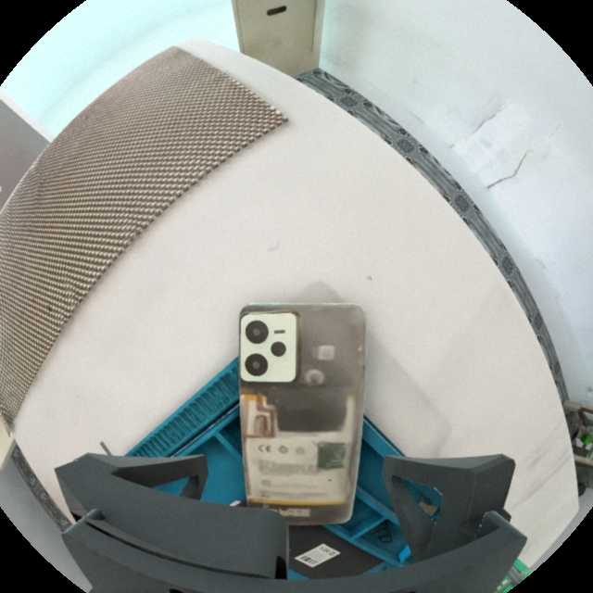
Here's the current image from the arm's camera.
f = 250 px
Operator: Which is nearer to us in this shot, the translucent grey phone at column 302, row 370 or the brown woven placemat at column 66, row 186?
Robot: the translucent grey phone
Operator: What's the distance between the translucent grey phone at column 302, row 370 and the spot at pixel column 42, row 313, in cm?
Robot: 26.9 cm
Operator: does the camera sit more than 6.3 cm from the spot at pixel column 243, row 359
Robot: yes
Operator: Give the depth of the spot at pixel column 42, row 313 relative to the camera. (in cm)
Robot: 16.3 cm
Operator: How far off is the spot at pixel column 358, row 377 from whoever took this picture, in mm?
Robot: 138 mm
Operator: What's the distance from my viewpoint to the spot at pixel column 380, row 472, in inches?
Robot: 6.0 in
